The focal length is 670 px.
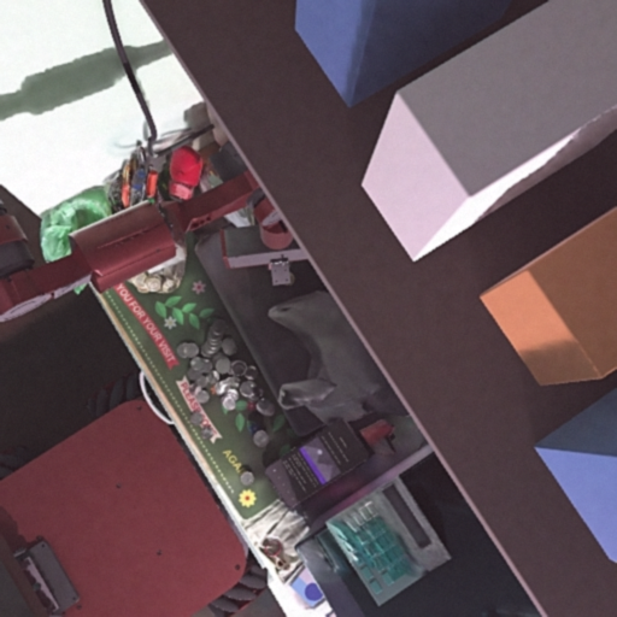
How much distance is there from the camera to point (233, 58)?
57.4 centimetres

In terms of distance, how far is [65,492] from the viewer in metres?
1.686

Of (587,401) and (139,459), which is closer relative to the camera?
(587,401)

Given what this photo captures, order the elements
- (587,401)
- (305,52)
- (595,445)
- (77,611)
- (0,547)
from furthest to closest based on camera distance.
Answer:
(77,611), (0,547), (305,52), (587,401), (595,445)

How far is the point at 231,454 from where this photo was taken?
44.29 inches

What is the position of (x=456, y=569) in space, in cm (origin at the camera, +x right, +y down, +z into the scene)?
(20.9, 36.9, 94.8)

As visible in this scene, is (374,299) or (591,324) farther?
(374,299)

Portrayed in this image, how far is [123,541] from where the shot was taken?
1.674 m

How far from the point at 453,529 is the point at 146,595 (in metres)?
1.008

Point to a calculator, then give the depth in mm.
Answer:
[380,528], 941 mm

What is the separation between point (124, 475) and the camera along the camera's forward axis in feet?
5.576

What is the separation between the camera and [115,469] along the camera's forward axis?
1701 millimetres

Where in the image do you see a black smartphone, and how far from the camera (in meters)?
(303, 482), 1.103 meters

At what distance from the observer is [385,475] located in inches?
43.70

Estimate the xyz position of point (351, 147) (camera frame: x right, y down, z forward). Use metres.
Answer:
(0.036, -0.136, 0.567)

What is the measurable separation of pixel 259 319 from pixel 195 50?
24.01 inches

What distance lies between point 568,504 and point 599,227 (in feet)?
0.728

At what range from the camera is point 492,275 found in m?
0.556

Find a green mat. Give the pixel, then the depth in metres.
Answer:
(164, 324), 1.153 metres

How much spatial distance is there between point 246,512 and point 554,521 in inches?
26.68
